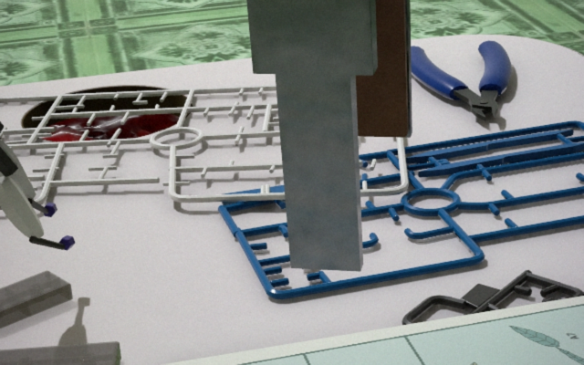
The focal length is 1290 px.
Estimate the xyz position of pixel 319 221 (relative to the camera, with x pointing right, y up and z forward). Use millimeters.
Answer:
(6, -9, 286)

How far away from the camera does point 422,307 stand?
45.0 centimetres

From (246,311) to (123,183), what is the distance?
0.429 ft

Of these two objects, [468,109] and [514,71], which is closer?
[468,109]

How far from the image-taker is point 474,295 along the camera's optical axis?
0.456 metres

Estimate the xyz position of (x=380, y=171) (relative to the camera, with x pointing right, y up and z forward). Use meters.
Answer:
(0.040, 0.005, 0.576)

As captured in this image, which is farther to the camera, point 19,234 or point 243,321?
point 19,234

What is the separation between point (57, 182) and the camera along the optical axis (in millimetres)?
571

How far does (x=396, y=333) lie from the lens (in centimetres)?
42.8

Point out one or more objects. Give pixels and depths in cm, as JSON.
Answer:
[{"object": "dark grey runner", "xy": [478, 296], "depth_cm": 45.6}, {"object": "blue handled side cutters", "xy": [487, 50], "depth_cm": 70.3}, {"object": "blue runner", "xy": [461, 171], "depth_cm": 56.7}, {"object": "white runner", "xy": [47, 183], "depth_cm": 56.9}, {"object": "plastic model", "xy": [22, 201], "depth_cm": 41.5}]

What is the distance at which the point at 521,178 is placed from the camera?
0.559m

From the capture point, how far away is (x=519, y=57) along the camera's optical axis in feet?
2.348

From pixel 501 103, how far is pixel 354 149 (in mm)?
384

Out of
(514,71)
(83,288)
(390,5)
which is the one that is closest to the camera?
(390,5)

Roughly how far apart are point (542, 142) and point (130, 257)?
20.6 centimetres

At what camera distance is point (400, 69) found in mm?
353

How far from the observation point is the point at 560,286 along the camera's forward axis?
0.458m

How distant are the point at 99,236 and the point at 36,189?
5.5cm
